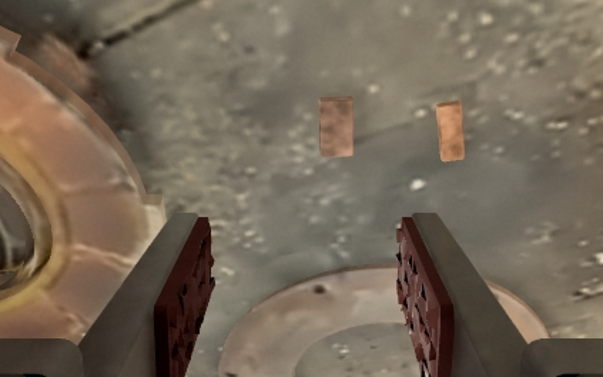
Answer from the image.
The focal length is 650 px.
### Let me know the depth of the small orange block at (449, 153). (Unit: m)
0.155 meters

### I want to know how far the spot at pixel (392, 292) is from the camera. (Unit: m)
0.187 meters

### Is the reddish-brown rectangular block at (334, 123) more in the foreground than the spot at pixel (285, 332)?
Yes

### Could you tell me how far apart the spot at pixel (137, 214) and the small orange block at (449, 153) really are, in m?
0.073 meters

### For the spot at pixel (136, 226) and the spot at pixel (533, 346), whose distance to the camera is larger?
The spot at pixel (136, 226)

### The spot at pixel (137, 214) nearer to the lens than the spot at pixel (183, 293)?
No

